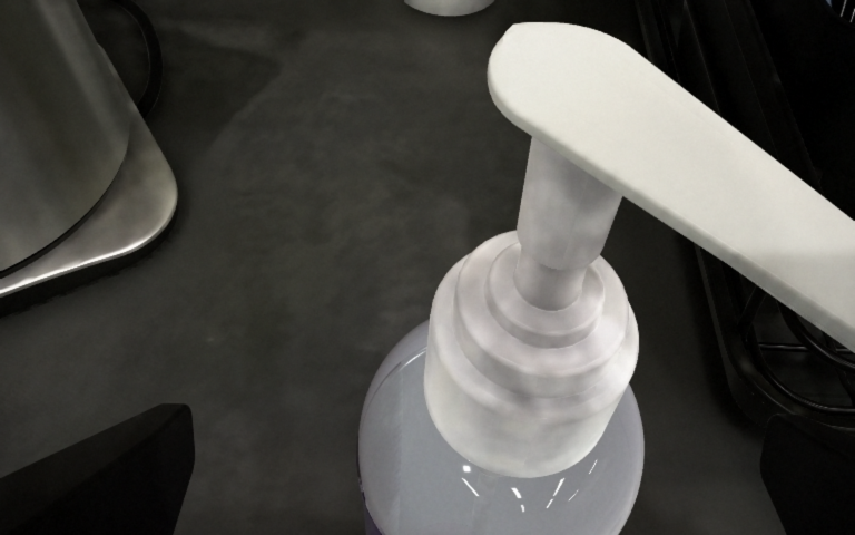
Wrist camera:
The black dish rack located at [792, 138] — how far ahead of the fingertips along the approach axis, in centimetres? 8.9
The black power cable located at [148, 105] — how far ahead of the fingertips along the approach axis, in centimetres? 26.9
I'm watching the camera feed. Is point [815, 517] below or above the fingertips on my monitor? below
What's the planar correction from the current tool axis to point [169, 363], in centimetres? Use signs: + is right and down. -10.6, 6.0
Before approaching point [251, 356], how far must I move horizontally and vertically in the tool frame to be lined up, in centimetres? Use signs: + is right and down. -7.5, 5.9
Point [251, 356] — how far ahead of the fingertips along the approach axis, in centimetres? 16.4
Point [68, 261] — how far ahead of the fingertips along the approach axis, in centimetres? 17.9
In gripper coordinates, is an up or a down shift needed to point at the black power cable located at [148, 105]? up
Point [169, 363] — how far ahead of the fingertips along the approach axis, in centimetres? 16.0
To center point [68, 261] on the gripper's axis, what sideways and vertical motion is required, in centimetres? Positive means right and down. -14.9, 2.5
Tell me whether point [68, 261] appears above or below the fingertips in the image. above
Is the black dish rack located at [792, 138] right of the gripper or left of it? right
